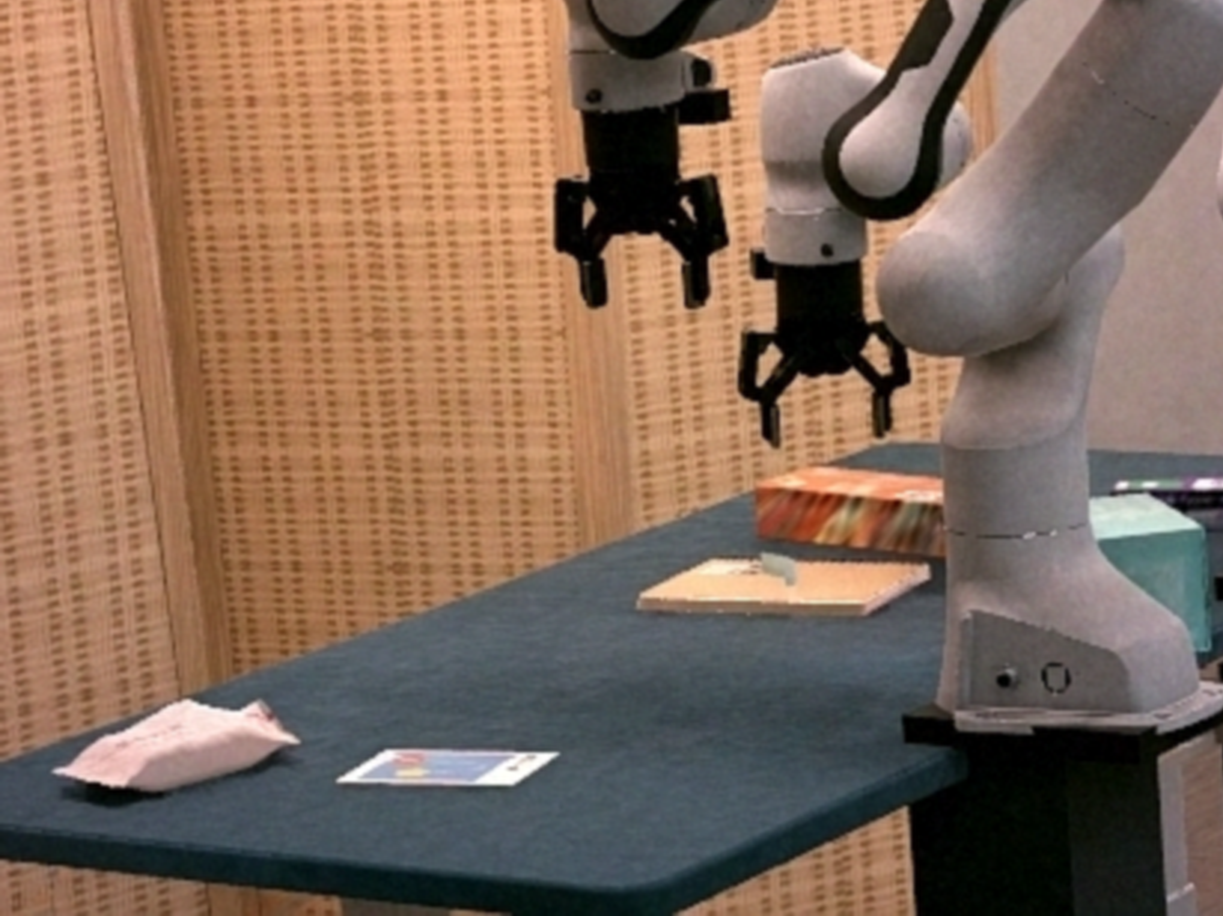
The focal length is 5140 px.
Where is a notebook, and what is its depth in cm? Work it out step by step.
Position in the image: (846, 578)
Opposite edges: (660, 583), (913, 588)
Span in pixels = sqrt((913 - 660)^2 + (588 - 583)^2) = 253 px
Physical span ≈ 22.1 cm
Distance = focal length * physical span / span in pixels = 5140 * 22.1 / 253 = 449.0 cm
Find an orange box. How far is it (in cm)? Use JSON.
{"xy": [891, 515], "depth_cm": 456.3}
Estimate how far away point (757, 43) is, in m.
5.333
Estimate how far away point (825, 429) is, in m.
5.417
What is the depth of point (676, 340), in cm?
531.8
